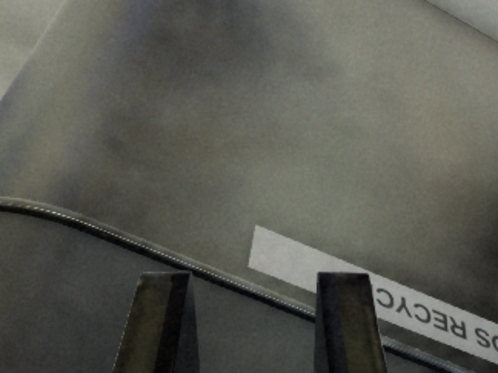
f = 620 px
**Where does the point at (x=169, y=92) sit laterally compared with the fingertips?**
The side-to-side move that centers the gripper on the point at (x=169, y=92) is 2.5 cm to the left.

**Measured only along the gripper's pointing direction, how far away from the fingertips is the point at (x=22, y=33)?**
Projected onto the approach axis, the distance from the fingertips to the point at (x=22, y=33) comes to 24.0 cm.

**Is the fingertip distance to the point at (x=162, y=115) shorter than 10 cm?**
yes

**How much does the wrist need to advance for the fingertips to be even with the point at (x=169, y=92)?**
Counting only the direction the gripper points, the point at (x=169, y=92) is ahead of the jaw tips by 8.6 cm.

**Say whether the arm needs to shift left or right to align with the point at (x=22, y=33).**
Compared with the jaws, the point at (x=22, y=33) is off to the left.

